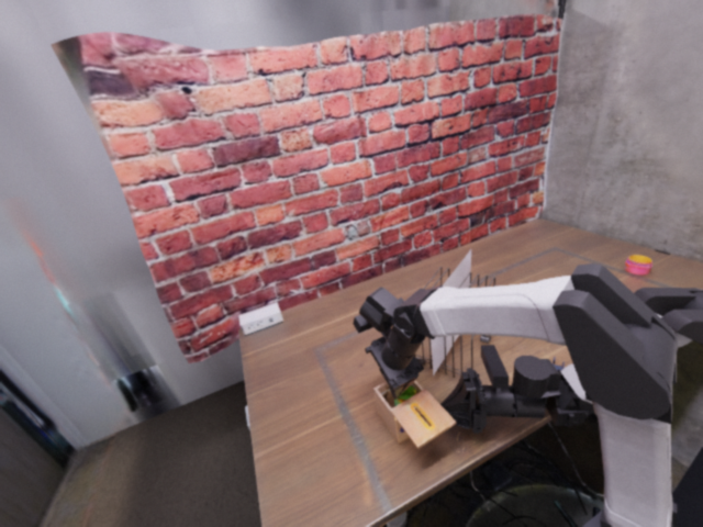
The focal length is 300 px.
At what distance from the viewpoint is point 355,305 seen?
3.586ft

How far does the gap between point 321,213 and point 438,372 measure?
62.9 cm

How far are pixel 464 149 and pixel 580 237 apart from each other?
0.626m

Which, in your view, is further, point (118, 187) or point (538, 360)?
point (118, 187)

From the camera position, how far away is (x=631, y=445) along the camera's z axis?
31.6 cm

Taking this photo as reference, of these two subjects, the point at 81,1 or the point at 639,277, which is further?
the point at 81,1

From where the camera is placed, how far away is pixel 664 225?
1.072m

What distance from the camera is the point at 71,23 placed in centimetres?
113.1

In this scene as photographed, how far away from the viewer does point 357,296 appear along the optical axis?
1140 millimetres

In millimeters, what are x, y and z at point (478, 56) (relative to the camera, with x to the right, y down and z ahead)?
(445, -727, 1063)

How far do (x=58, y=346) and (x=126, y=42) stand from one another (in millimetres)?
1564

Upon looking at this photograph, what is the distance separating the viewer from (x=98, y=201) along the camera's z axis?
4.471 feet

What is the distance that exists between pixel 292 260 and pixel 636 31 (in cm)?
137.3

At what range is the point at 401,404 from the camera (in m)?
0.613

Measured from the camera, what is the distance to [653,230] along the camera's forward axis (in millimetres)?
1105

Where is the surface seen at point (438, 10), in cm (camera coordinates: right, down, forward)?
(46.7, -135.4, 162.0)

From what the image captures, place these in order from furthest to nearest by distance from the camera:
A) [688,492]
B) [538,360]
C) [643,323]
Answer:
[688,492], [538,360], [643,323]

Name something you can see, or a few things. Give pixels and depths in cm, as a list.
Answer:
- wooden box (408, 423): 57.6 cm
- white power outlet box (268, 313): 105.0 cm
